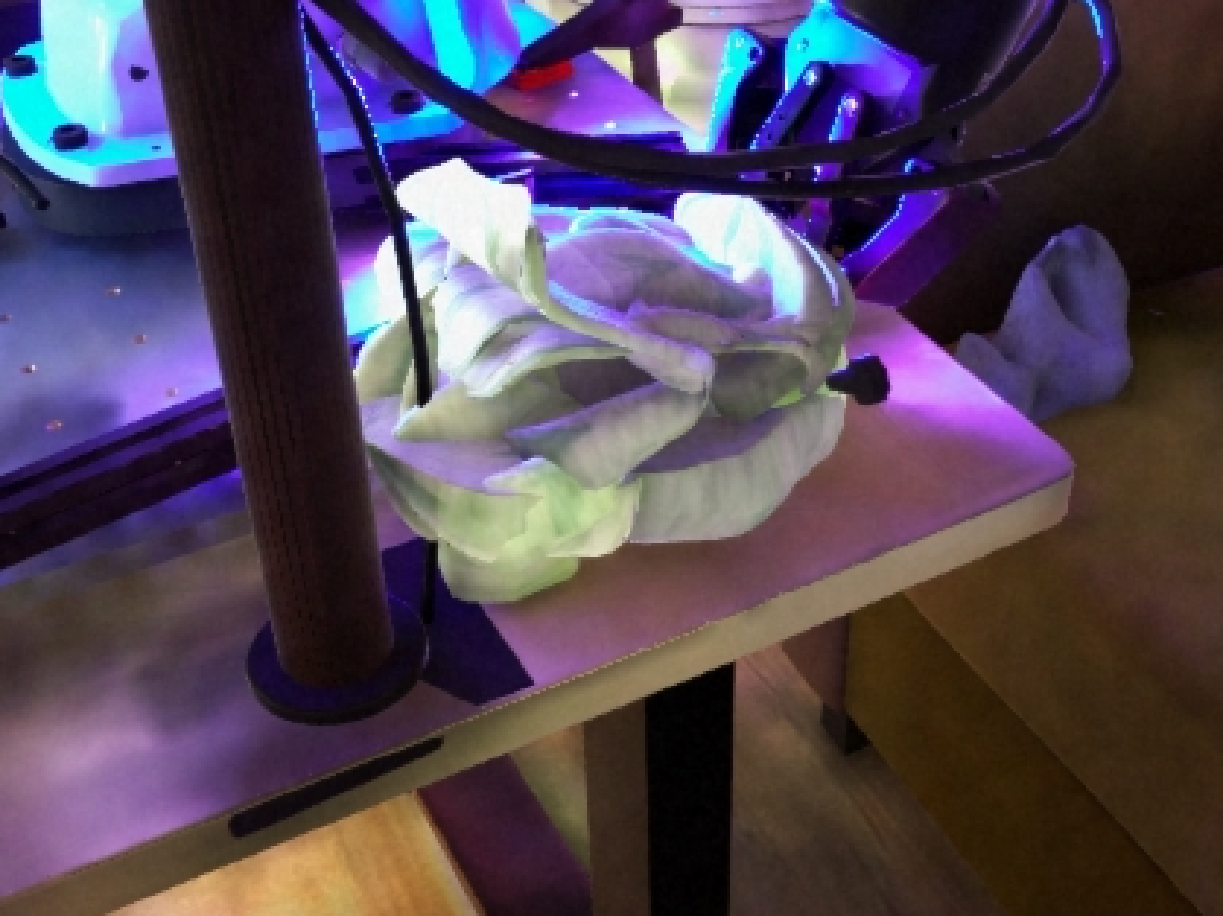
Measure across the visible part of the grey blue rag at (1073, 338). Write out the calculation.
Actual size ~ 10.1 cm
Edge pixels: (1016, 287), (1123, 384)
Apparent size = sqrt((1123 - 1016)**2 + (384 - 287)**2) = 144 px
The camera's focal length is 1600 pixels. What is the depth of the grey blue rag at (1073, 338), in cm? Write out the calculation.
Distance = focal length * actual size / apparent size = 1600 * 10.1 / 144 = 112.2 cm
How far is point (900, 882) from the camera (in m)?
1.307
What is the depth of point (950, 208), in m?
0.518
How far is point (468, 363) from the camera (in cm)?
46.8
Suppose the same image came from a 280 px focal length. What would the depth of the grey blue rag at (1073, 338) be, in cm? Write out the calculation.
Distance = focal length * actual size / apparent size = 280 * 10.1 / 144 = 19.6 cm
